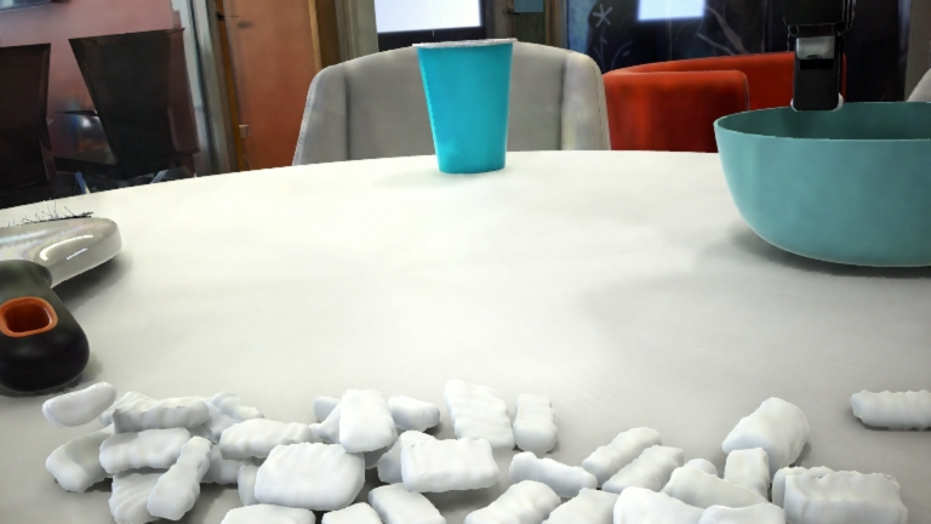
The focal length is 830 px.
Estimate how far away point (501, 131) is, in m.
0.763
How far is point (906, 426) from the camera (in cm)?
25.5
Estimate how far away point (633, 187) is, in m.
0.657
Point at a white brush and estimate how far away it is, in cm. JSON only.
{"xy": [45, 346], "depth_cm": 32.1}
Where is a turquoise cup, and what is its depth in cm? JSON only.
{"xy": [483, 79], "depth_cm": 73.5}
